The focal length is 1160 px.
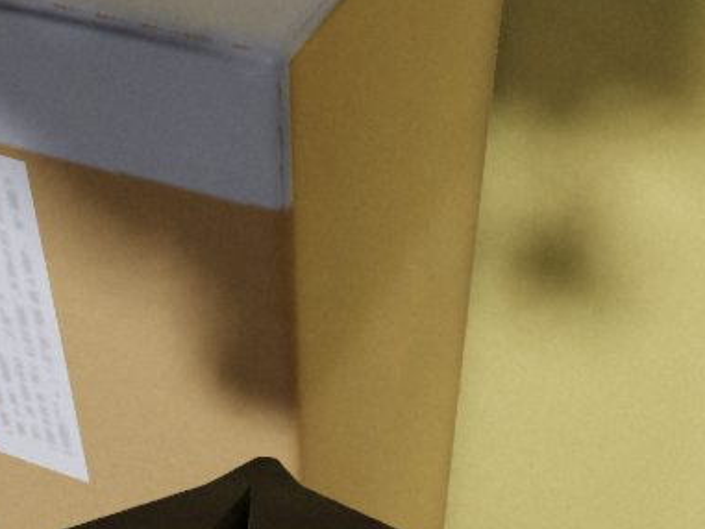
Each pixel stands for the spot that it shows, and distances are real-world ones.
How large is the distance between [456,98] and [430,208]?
0.03 m

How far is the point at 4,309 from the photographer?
25.9 cm

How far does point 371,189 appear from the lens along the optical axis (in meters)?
0.25

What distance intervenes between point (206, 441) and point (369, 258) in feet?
0.18

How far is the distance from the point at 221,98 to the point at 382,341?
0.12 m

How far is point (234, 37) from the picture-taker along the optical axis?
0.19m

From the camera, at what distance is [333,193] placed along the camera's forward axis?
0.753 feet

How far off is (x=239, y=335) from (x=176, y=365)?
0.02 meters

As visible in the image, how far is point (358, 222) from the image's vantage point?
251 mm

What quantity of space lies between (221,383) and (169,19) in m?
0.09

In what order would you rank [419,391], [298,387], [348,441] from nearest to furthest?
[298,387]
[348,441]
[419,391]

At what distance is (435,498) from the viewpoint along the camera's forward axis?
0.46 m

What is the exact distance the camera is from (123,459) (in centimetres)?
28.1

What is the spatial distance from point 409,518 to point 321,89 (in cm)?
24.2

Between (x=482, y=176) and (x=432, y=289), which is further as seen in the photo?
(x=482, y=176)

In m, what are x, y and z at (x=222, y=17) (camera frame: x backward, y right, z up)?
(-0.193, -0.021, 0.041)

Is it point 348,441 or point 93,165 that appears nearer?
point 93,165

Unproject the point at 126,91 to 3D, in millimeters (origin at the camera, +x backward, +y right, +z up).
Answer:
(-203, -39, 30)

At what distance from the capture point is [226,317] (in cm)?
23.1

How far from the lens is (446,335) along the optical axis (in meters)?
0.39

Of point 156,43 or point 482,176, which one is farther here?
point 482,176

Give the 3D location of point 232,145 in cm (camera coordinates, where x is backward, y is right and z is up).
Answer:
(-20.1, -2.1, 2.1)

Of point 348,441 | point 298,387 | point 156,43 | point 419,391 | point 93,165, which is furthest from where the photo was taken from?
point 419,391
